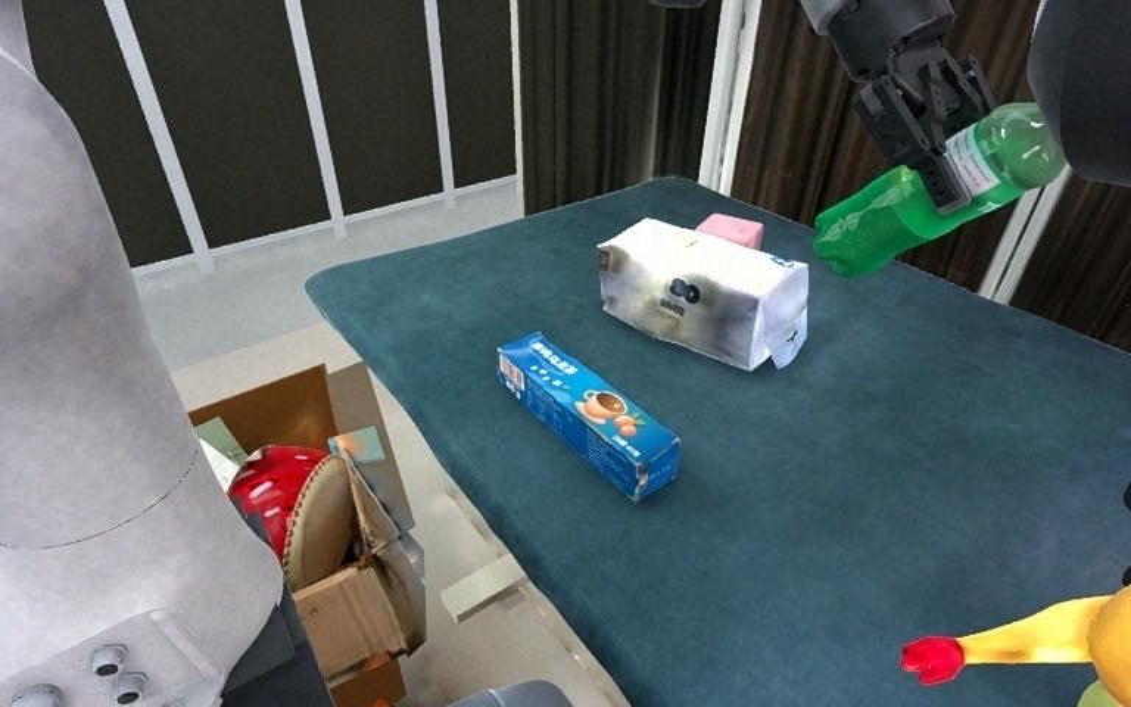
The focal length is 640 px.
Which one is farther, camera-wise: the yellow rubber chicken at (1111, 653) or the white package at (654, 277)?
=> the white package
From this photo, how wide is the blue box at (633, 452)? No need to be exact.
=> 7 cm
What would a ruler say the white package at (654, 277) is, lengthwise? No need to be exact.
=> 24 cm
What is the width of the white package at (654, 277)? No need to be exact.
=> 13 cm
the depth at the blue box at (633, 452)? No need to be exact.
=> 53 cm
